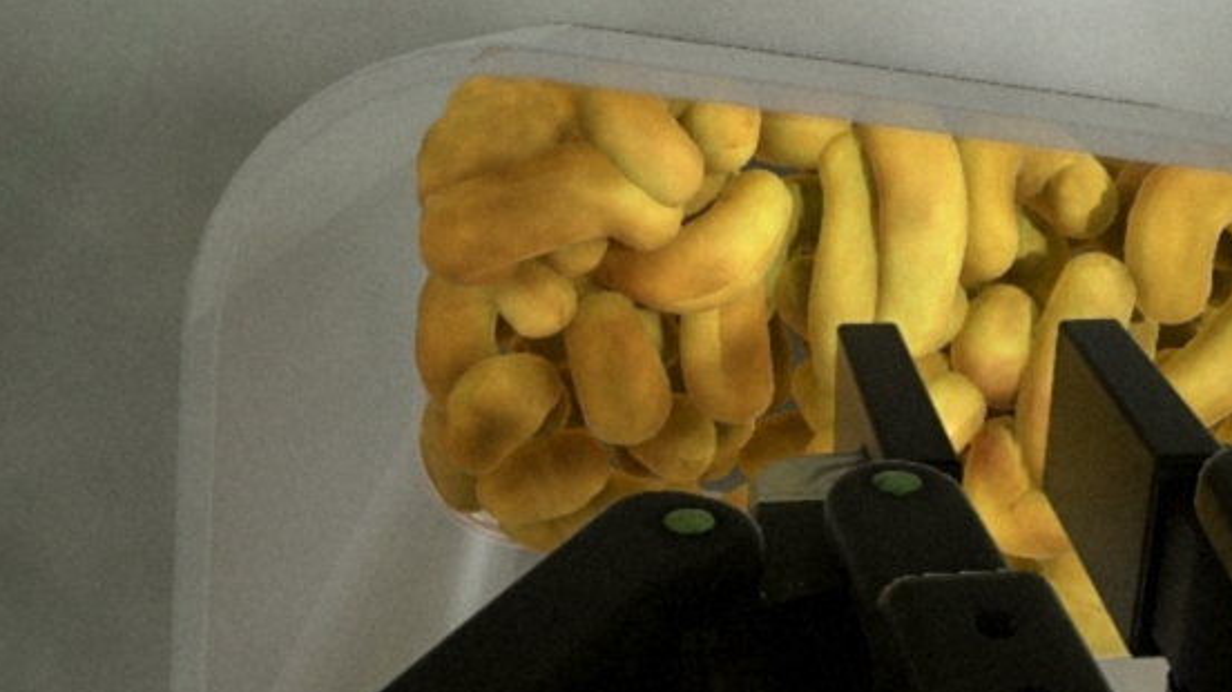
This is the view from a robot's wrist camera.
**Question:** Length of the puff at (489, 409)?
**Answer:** 0.9 inches.

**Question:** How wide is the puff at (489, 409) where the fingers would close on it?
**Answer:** 0.6 inches.

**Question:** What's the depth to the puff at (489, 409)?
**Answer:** 9.1 inches.

